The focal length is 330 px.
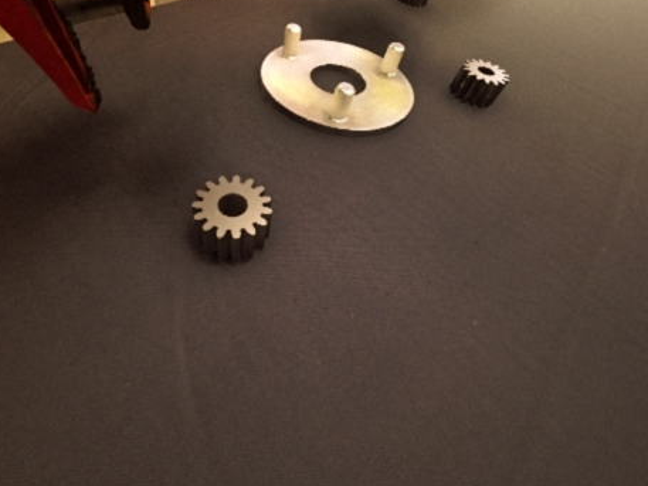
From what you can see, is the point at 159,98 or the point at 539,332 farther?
the point at 159,98

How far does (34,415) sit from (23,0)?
0.496ft

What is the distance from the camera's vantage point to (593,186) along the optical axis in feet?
0.93

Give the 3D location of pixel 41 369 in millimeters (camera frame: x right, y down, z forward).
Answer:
(-120, 53, 132)

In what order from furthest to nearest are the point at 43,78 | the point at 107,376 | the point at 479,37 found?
the point at 479,37 > the point at 43,78 > the point at 107,376

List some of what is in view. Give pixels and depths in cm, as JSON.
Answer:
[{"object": "metal carrier plate", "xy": [369, 115], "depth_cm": 26.0}, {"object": "metal planetary gear", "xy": [491, 82], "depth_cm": 29.6}]

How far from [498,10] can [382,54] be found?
10.49 inches

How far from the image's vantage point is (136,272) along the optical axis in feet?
0.53

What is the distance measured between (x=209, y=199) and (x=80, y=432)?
0.11 m

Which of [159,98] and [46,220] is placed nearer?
[46,220]

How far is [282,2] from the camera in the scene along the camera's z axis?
1.179 feet

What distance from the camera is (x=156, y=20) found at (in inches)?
11.28

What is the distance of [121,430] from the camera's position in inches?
5.12

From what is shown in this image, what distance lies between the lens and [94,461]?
0.12 metres

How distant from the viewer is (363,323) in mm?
178

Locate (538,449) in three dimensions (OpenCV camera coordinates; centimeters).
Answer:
(9.1, 8.8, 16.8)

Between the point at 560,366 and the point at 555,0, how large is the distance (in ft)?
2.05

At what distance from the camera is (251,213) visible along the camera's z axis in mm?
166
